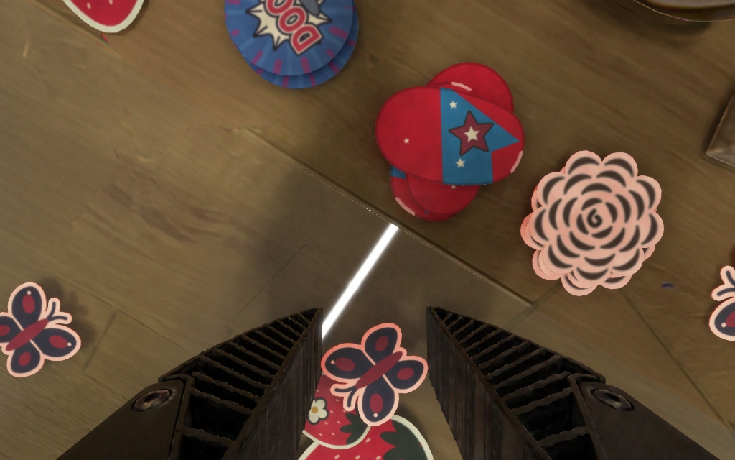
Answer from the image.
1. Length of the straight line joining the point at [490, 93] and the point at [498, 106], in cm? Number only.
0.8
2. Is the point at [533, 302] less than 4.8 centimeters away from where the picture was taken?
no
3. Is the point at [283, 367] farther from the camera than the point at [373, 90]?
no
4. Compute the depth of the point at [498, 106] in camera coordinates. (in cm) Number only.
9.8
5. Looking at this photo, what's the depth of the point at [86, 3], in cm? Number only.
10.0
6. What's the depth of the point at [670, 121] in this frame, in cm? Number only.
10.3
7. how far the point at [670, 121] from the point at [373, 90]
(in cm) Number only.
12.7
